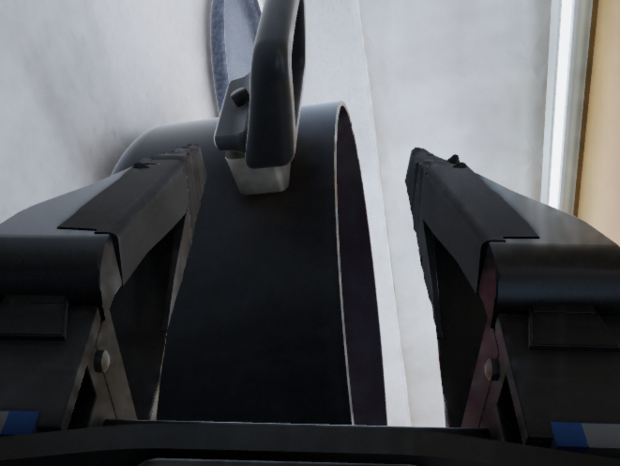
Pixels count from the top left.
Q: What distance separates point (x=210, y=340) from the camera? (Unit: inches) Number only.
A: 10.0
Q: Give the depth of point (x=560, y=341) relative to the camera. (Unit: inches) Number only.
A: 3.5
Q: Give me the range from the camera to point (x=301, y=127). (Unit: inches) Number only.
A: 11.9
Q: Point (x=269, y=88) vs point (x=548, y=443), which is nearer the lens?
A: point (x=548, y=443)
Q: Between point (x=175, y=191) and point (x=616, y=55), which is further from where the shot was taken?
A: point (x=616, y=55)
